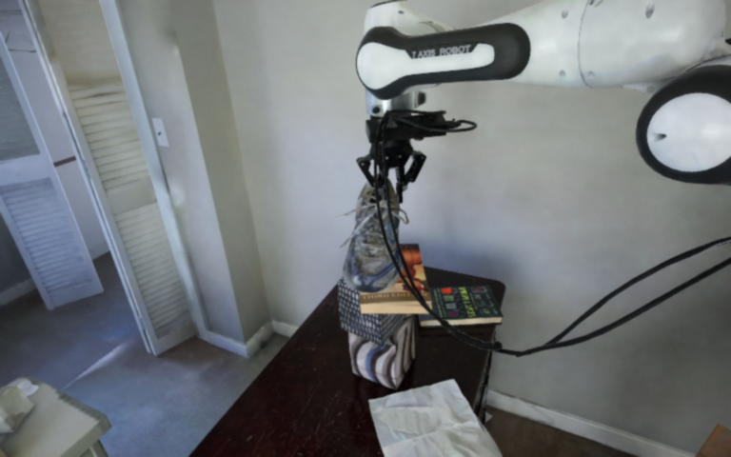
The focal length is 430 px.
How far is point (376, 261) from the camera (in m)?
0.755
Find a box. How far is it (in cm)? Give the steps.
Position in the image: (369, 365)
Edges: (350, 353), (414, 350)
Apparent span = sqrt((414 - 350)^2 + (353 - 350)^2) = 64 px
True span: about 15.7 cm
Distance from the camera = focal length * true span / apparent span = 430 * 15.7 / 64 = 105.5 cm
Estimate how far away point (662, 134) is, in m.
0.390
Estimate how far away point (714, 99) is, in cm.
35.4
